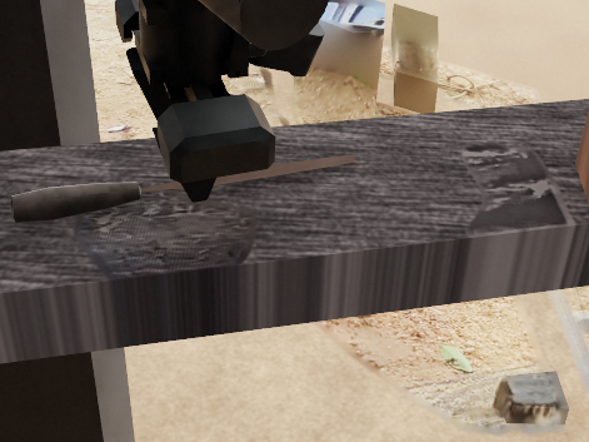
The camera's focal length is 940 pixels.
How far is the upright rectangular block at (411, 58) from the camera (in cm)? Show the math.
Actual size ≈ 12.0 cm
Opposite edges: (392, 58), (438, 58)
Size in the image = 438 - 392 = 46 px
Distance from the camera = focal length × actual size / size in the image = 940 × 12.0 / 46 = 245.2 cm
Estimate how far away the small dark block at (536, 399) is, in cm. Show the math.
Actual size ≈ 10.8 cm
Opposite edges: (499, 403), (565, 397)
Size in the image = √((565 - 499)² + (403 - 397)²) = 66 px
Distance from the camera = focal length × actual size / size in the image = 940 × 10.8 / 66 = 153.8 cm
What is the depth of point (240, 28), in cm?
46.5
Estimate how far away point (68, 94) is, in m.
0.928
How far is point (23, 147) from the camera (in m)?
0.912
